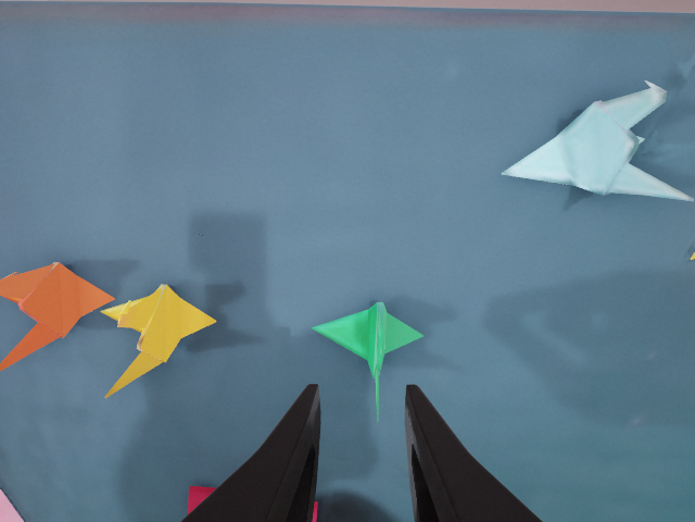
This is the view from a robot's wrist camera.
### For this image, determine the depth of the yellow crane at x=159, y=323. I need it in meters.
0.167

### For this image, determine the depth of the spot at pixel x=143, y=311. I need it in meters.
0.156

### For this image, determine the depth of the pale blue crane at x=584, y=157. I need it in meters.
0.152

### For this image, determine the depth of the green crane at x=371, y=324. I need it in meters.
0.171

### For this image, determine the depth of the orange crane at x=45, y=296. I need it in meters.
0.166

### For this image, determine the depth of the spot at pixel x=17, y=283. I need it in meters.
0.153

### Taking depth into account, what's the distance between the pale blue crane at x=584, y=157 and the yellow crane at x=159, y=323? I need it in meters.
0.199

